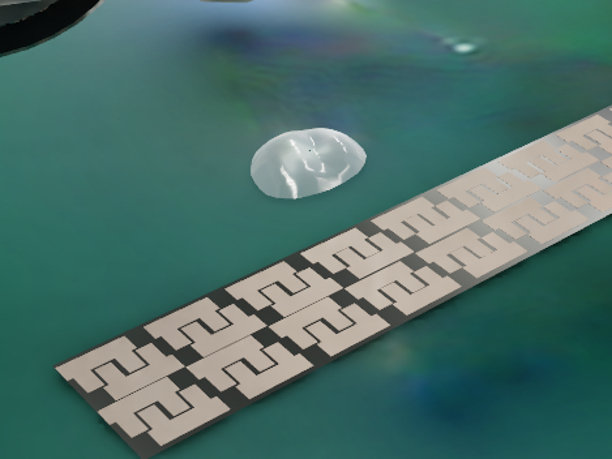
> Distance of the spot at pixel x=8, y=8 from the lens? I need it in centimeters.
~32.2 cm
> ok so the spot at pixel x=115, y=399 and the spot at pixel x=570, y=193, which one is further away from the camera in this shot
The spot at pixel x=570, y=193
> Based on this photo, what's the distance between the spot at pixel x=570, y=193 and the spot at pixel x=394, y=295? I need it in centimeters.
~10.6 cm
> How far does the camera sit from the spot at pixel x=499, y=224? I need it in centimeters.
~55.6 cm
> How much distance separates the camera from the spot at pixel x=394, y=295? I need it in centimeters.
~51.5 cm
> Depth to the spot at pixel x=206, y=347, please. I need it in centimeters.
~48.6 cm
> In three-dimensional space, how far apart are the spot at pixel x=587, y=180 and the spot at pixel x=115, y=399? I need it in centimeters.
~23.3 cm
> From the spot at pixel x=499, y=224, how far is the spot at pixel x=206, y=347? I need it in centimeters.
~13.9 cm
